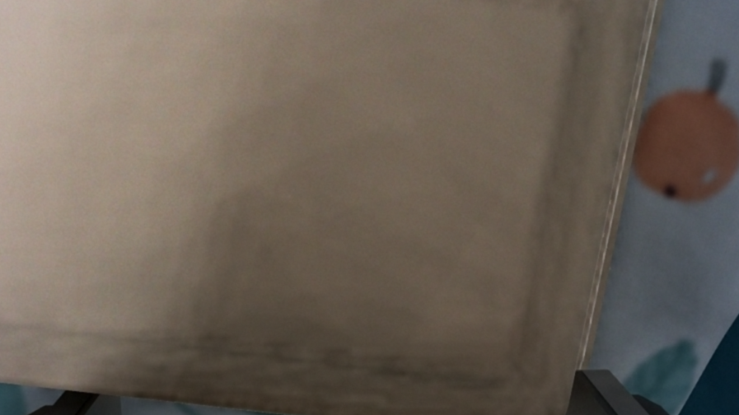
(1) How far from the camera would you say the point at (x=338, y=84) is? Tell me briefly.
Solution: Maybe 11.1 centimeters.
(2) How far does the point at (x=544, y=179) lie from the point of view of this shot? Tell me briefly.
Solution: 11.5 centimeters.
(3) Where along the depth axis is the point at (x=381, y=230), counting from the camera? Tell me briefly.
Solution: 11.5 centimeters, roughly.
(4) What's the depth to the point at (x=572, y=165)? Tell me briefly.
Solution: Roughly 11.4 centimeters from the viewpoint.
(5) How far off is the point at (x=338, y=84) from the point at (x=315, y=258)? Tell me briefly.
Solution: Straight line: 2.7 centimeters.
